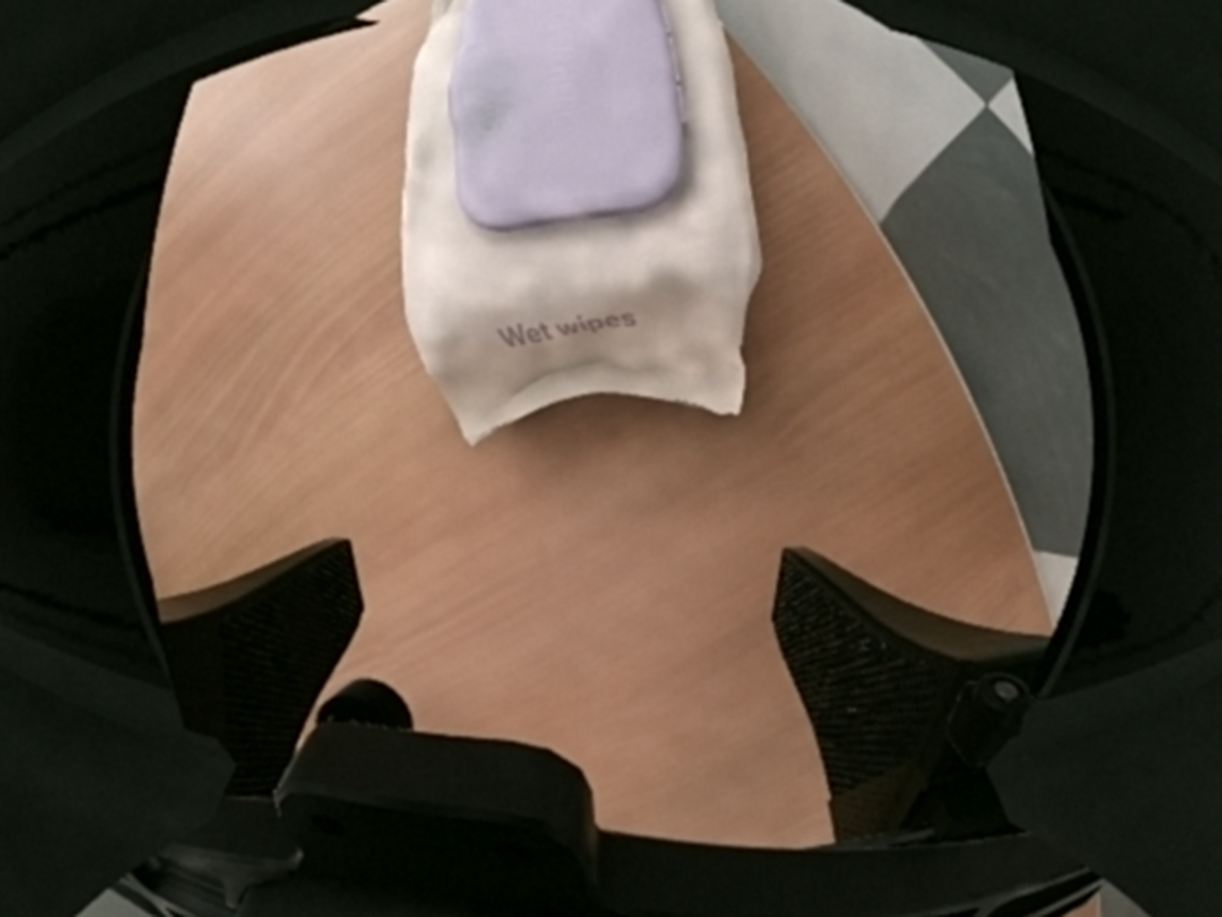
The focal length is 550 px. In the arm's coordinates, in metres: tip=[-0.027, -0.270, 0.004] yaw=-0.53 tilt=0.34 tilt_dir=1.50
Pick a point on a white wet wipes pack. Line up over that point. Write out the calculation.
White wet wipes pack: at (551, 259)
Where the gripper would land: (618, 528)
Error right in the picture ≈ -0.010 m
Error up in the picture ≈ 0.083 m
Picture right, in the arm's axes = (cos(yaw), sin(yaw)) = (cos(-0.53), sin(-0.53)) = (0.863, -0.506)
Picture up, in the arm's axes = (-sin(yaw), cos(yaw)) = (0.506, 0.863)
Move = error right × picture right + error up × picture up = -0.010 × (0.863, -0.506) + 0.083 × (0.506, 0.863) = (0.033, 0.077) m
Target = tip + move = (-0.027, -0.270) + (0.033, 0.077) = (0.006, -0.193) m
Distance to move = √(0.033² + 0.077²) = 0.084 m
Lined up before the move (within 0.02 m)? 0.084 ≥ 0.02, so no
